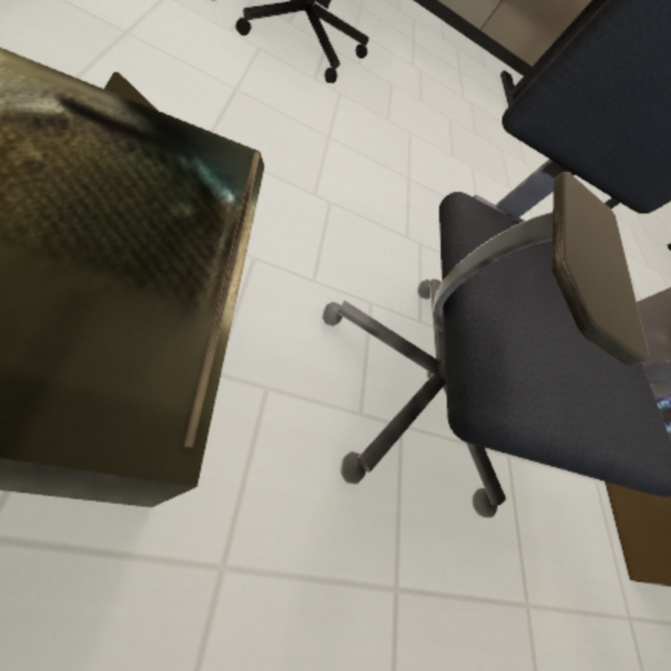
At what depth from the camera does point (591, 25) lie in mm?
487

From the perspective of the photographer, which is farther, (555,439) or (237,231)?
(555,439)

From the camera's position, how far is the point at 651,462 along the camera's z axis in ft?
2.017

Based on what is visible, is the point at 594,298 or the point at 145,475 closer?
the point at 145,475

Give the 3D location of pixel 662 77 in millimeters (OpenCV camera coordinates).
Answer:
(513, -410, 519)

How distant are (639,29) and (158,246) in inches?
27.95

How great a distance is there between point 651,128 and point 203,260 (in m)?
0.775

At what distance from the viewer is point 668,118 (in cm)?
57.4

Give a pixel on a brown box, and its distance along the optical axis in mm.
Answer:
(102, 317), 284 mm

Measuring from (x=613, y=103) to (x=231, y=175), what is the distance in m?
0.643

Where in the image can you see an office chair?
(651, 117)

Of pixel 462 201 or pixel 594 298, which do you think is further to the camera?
pixel 462 201

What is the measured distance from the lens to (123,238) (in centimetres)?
30.9

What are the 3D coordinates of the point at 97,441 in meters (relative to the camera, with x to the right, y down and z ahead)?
(-0.151, 0.061, 0.260)

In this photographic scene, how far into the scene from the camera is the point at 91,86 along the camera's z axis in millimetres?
356

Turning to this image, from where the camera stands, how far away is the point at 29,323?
26.3 cm

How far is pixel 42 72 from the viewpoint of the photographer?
33.7 cm

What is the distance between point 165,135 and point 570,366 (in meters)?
0.663

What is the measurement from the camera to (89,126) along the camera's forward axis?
0.331 metres
